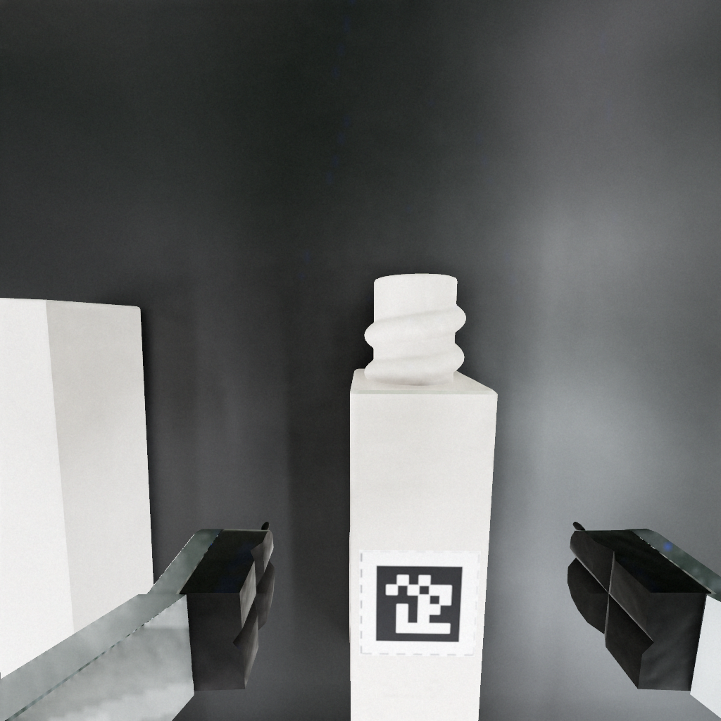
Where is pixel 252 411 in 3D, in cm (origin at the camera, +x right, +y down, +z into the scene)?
(-3.5, 1.6, 9.8)

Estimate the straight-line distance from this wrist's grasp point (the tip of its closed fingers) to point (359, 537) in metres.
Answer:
0.01

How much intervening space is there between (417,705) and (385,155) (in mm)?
144

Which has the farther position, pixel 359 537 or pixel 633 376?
pixel 633 376

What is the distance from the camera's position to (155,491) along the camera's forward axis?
101 millimetres

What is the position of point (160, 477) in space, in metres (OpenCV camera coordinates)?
(-0.067, 0.039, 0.101)

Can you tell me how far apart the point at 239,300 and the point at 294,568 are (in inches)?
3.64

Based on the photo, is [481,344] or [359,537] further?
[481,344]

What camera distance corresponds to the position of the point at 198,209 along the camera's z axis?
0.296 feet

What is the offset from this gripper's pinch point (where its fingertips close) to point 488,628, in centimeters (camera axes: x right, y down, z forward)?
(3.2, 5.2, 4.1)

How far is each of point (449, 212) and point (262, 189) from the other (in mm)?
56

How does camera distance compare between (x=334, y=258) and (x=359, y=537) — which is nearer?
(x=359, y=537)

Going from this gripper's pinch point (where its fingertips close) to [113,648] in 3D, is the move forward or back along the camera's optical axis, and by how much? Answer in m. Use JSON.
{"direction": "back", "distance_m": 0.027}

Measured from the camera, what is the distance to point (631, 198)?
0.09 m

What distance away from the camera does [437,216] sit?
90 mm

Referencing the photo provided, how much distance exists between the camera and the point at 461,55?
8.4cm

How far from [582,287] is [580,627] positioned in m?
0.12

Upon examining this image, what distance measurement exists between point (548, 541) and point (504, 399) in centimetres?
5.2

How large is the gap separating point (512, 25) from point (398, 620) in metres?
0.16

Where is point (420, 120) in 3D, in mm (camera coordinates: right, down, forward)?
(17, -69, 86)

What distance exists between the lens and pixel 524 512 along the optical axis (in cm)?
10.1

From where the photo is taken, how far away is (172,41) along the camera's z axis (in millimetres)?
85

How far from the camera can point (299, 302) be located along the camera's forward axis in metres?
0.09

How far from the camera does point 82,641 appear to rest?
0.128 ft

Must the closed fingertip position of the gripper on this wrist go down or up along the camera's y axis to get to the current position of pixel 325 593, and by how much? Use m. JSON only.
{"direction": "down", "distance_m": 0.039}
